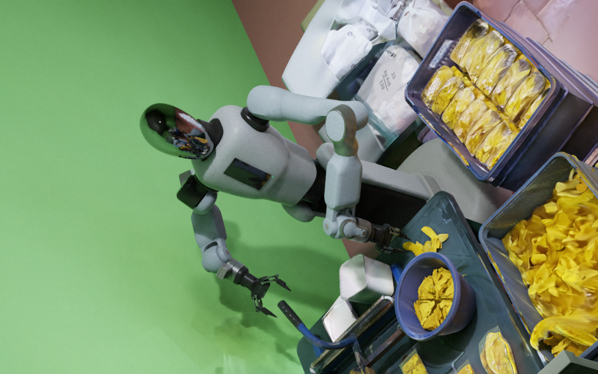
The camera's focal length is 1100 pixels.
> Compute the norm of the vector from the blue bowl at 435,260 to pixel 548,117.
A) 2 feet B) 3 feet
A
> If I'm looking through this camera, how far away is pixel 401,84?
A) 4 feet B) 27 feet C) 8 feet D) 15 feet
D
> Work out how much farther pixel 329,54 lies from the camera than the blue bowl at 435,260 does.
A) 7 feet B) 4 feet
B
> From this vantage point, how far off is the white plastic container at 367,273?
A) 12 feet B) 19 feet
A
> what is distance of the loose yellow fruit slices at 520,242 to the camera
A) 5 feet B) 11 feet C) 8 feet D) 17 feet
B
